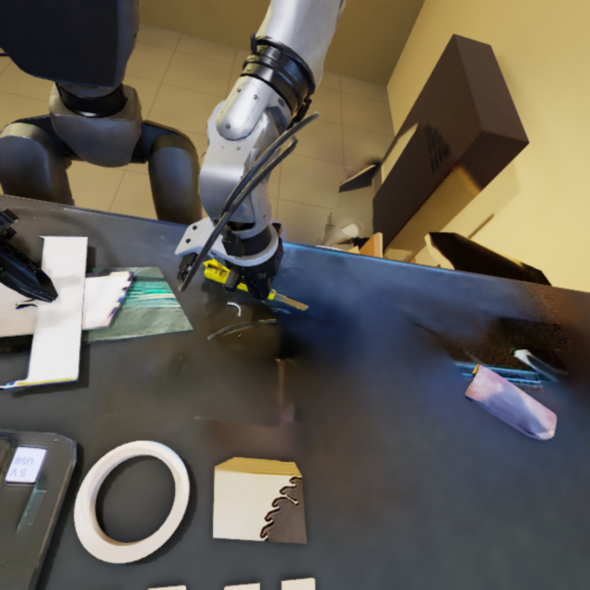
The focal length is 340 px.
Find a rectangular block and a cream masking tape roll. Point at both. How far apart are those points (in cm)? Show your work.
Rectangular block: pixel (256, 512), depth ≈ 34.2 cm
Cream masking tape roll: pixel (84, 525), depth ≈ 29.8 cm
Gap in the image plane ≈ 14.8 cm
Depth gap = 34.2 − 29.8 = 4.4 cm
Straight-line distance = √(gap in the image plane² + depth gap²) = √(14.8² + 4.4²) = 15.4 cm
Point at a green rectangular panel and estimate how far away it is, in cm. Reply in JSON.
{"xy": [162, 312], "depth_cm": 42.1}
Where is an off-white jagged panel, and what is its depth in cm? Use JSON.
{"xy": [99, 289], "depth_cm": 40.8}
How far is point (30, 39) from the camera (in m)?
0.407
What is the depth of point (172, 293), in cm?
43.5
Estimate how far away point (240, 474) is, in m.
0.355
